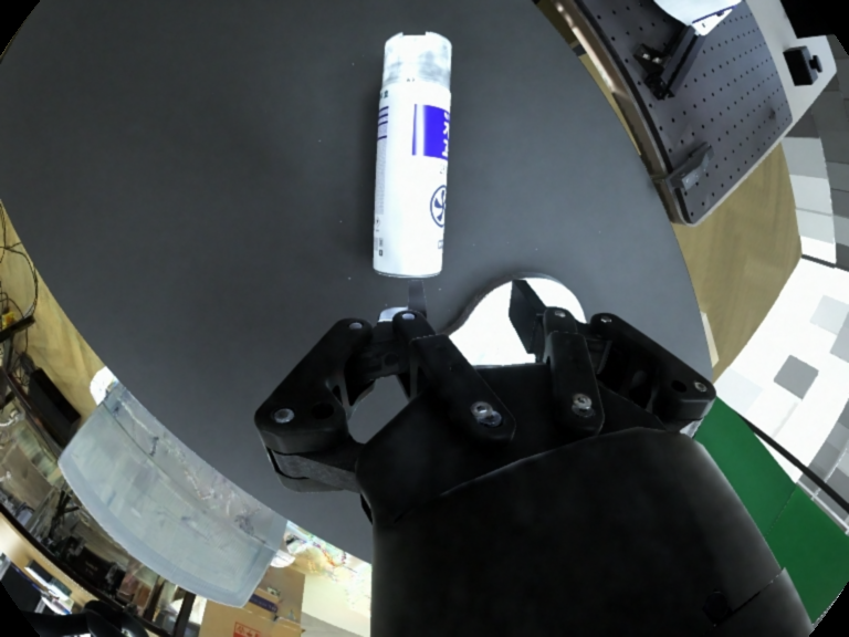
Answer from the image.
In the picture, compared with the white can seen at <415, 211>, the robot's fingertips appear lower.
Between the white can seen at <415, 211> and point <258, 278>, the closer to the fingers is the white can.
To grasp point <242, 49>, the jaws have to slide left.
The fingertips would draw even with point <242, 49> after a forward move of 18.5 cm.
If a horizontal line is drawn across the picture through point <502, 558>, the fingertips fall above it.
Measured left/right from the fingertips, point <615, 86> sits 22.0 cm to the right.
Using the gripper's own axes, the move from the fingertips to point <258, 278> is 18.0 cm to the left, 4.1 cm down and 14.9 cm forward.
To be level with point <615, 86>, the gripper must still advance 22.7 cm.
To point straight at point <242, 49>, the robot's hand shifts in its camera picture up.
